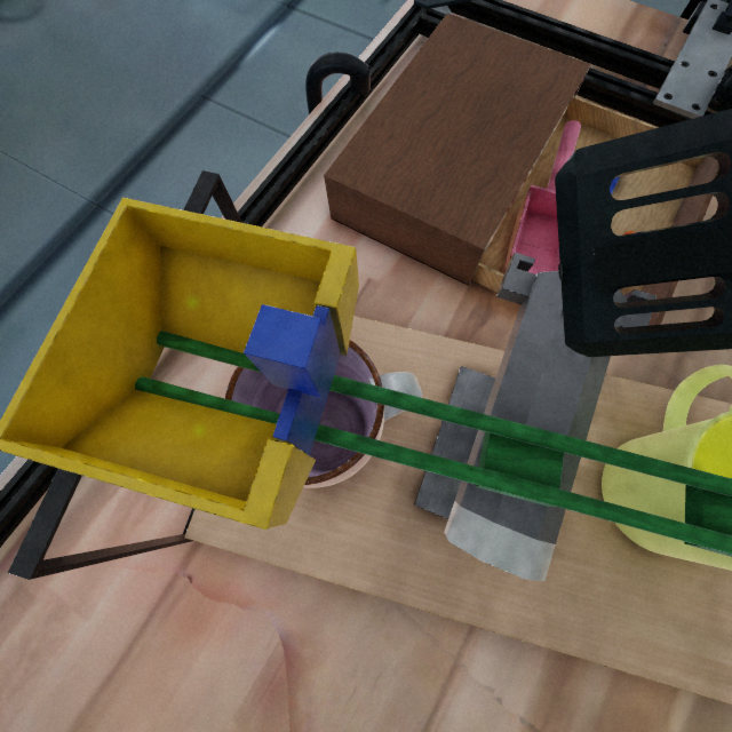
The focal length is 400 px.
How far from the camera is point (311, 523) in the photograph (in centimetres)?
28.8

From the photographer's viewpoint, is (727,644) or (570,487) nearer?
(570,487)

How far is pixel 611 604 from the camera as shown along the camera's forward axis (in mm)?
268

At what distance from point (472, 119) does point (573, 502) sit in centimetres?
36.6

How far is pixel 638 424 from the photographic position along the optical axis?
304 mm

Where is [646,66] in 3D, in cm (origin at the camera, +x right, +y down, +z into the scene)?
(31.5, -33.6, 45.2)

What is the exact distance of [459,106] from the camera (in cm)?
38.3

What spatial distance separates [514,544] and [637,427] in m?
0.185

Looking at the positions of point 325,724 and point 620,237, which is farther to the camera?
point 325,724

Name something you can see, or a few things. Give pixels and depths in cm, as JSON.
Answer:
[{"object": "yellow container", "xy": [78, 420], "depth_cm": 13.0}]

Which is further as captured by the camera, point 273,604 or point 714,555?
point 273,604

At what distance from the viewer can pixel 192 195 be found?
0.698 ft

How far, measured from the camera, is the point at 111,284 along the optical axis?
13.0cm

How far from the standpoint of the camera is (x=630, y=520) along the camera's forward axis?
141mm

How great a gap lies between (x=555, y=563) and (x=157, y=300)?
0.291 metres

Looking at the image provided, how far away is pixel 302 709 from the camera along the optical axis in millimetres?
289

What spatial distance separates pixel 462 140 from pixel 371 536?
0.350 metres

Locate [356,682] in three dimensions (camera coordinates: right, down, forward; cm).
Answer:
(-0.7, 23.0, 29.3)
